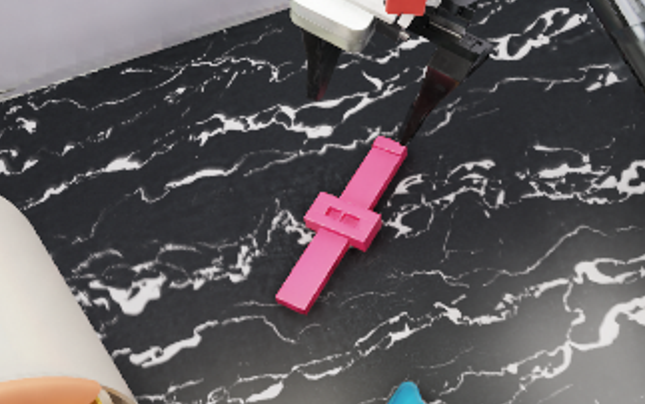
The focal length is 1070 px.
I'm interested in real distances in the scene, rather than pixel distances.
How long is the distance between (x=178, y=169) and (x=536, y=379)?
33.0 cm

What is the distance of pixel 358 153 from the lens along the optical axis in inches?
33.40

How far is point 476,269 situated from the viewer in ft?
2.539

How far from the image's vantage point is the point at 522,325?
0.744 m

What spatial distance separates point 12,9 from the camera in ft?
2.915

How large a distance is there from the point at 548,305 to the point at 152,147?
34.6 cm

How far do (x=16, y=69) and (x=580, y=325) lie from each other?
0.531 m

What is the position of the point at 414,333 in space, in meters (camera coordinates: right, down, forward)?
(0.064, 0.091, 0.753)

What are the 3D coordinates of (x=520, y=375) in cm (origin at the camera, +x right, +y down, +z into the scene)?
(13.2, 11.6, 72.3)

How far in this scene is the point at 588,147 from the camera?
0.819 m

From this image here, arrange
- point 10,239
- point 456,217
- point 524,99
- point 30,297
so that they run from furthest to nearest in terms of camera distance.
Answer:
point 524,99 → point 456,217 → point 10,239 → point 30,297

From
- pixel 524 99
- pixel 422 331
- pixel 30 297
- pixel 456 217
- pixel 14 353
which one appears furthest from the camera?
pixel 524 99

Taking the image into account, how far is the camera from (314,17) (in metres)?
0.513

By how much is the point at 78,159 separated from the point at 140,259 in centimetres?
12.1

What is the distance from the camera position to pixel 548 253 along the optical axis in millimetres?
773

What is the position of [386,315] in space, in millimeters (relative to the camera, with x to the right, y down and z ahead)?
(45, 80, 764)

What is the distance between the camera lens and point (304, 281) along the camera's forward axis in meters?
0.779

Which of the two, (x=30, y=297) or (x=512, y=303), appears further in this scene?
(x=512, y=303)

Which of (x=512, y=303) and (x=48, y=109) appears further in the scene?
(x=48, y=109)

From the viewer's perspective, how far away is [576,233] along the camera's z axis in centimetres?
77.9

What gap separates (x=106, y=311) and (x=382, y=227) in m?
0.216

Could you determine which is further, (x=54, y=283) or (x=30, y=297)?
(x=54, y=283)

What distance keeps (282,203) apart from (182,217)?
8.0cm
